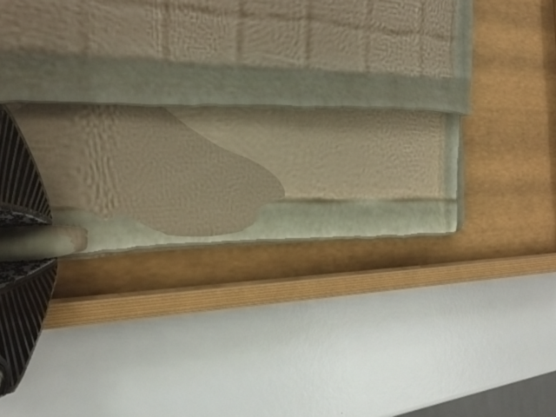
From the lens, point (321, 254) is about 26.7 cm away.
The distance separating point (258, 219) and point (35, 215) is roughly 8.9 cm.
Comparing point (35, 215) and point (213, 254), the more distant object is point (213, 254).
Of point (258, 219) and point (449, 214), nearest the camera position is point (258, 219).
